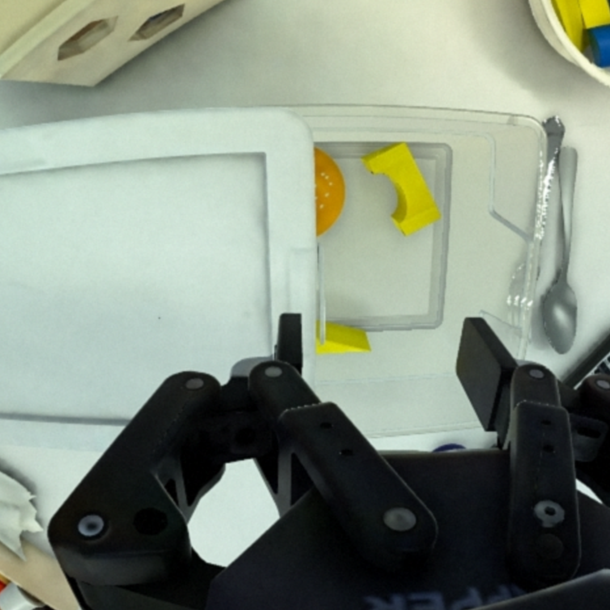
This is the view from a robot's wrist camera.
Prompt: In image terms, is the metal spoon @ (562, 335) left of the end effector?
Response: No

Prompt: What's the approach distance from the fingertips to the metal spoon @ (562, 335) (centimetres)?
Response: Still 21.2 centimetres.

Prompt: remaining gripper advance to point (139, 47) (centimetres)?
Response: 20.9 centimetres forward.

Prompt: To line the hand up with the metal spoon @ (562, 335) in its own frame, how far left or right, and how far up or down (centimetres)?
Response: Go 20.7 centimetres to the right and 10.7 centimetres down.

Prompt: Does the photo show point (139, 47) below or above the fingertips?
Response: In the photo, point (139, 47) is above the fingertips.

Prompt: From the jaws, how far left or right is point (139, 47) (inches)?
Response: 5.4 inches to the left, approximately.

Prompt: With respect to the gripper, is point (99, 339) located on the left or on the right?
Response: Left!

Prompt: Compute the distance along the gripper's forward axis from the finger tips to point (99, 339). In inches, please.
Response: 3.9 inches along the approach axis.

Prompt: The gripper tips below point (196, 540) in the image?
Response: No.

